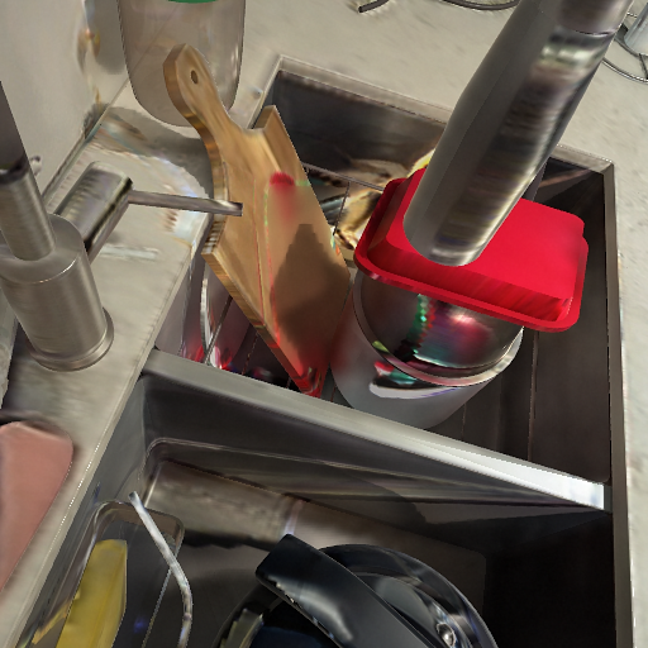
Pixel [468, 268] lies at roughly 0.483m from the camera.
Taking depth into account, pixel [468, 268] and the thin curved rod at pixel [170, 560] are 0.321m apart.
Measured point to point, pixel [422, 639] and the container at pixel [399, 403] are 0.276m apart.
In camera coordinates, the wooden cutting board at pixel [291, 230] has a depth of 0.627m.
The camera is separated from the yellow sponge at pixel [101, 573] by 0.387m.
The vector from the wooden cutting board at pixel [291, 230] to the yellow sponge at pixel [101, 573] has a length of 0.379m.
